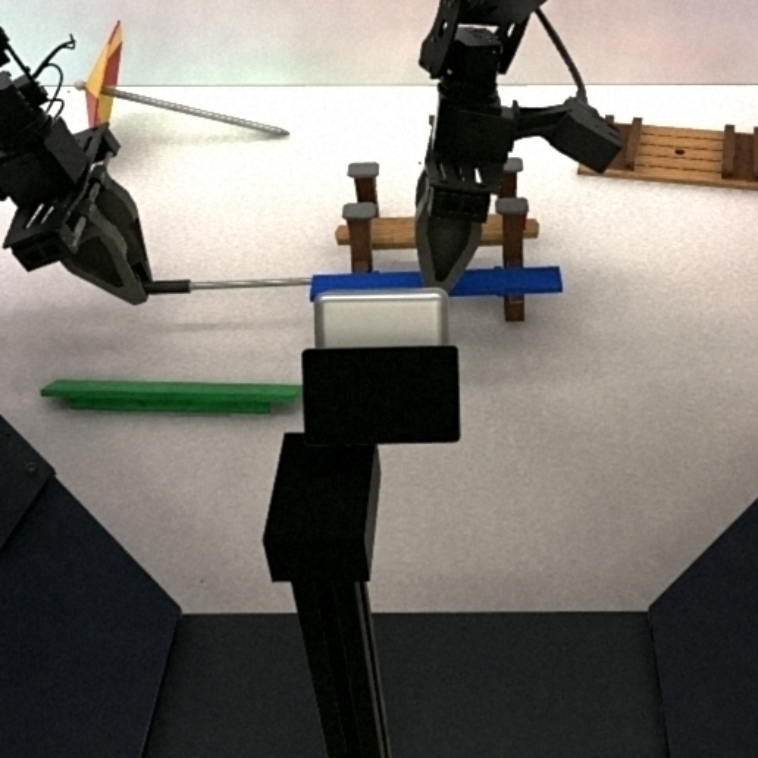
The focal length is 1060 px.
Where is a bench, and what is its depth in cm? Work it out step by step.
Location: (196, 392)
Edges: (41, 394), (296, 399)
Size in the image = √((296 - 41)² + (399 - 394)²) = 255 px
True size ≈ 19.0 cm
Distance from the camera = focal length × true size / size in the image = 1060 × 19.0 / 255 = 79.0 cm
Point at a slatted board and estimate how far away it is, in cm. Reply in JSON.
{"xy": [757, 171], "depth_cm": 99.6}
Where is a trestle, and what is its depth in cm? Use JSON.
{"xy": [367, 182], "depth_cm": 88.4}
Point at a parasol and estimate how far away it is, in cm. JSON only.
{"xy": [102, 112], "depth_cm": 109.9}
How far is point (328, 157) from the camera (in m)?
1.069
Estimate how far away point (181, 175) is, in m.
1.050
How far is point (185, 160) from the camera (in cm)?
107.2
